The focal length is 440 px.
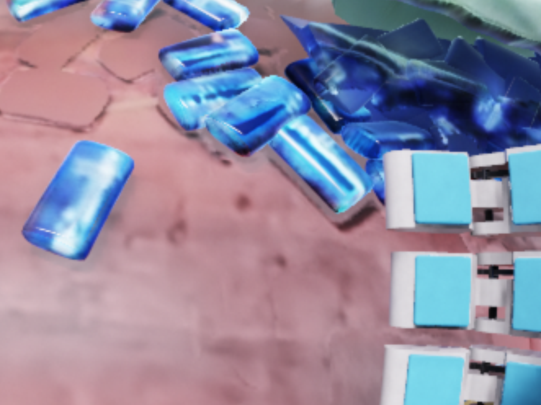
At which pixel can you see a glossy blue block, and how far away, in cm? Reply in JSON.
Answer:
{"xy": [69, 232], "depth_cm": 18.6}

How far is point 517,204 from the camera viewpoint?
0.120 meters

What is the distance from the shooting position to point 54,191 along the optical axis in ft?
0.643

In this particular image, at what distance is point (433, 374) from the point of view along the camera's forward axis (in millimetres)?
123

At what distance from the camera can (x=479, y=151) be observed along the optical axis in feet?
0.996

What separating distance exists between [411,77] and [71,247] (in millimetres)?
245

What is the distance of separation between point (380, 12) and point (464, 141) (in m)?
0.121

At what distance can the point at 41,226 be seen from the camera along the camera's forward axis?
7.23 inches

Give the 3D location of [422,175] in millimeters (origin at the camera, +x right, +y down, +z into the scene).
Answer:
(46, -9, 129)

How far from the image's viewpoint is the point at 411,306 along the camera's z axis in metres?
0.132

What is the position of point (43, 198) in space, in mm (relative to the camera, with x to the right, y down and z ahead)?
(-109, -6, 194)

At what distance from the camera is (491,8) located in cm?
19.0

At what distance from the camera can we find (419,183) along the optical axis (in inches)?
5.07
